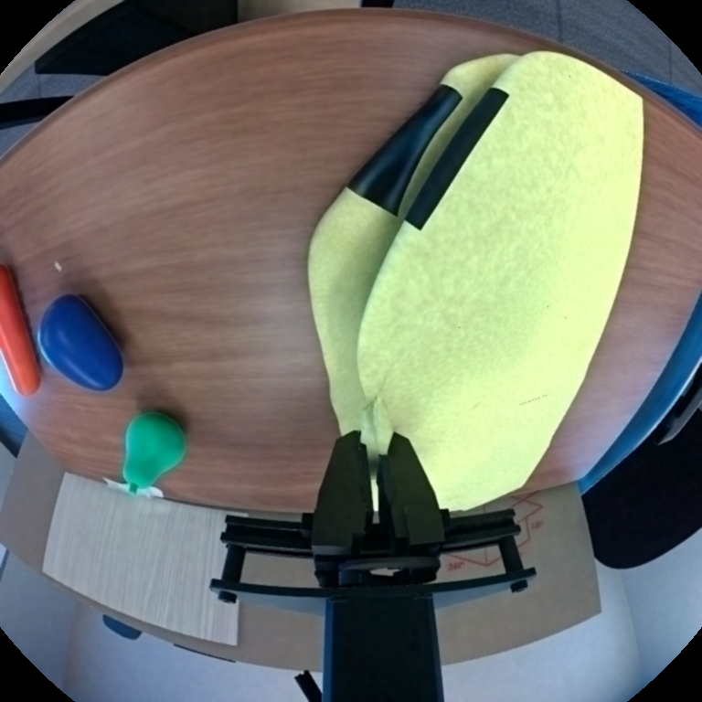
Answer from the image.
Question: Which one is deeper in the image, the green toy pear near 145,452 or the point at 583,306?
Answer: The green toy pear near 145,452 is farther.

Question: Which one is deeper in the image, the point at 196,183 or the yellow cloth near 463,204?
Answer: The point at 196,183 is farther.

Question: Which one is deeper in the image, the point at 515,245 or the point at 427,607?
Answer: The point at 515,245 is farther.

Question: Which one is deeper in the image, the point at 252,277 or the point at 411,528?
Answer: The point at 252,277 is farther.

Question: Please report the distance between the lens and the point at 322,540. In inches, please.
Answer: Around 3.0 in.

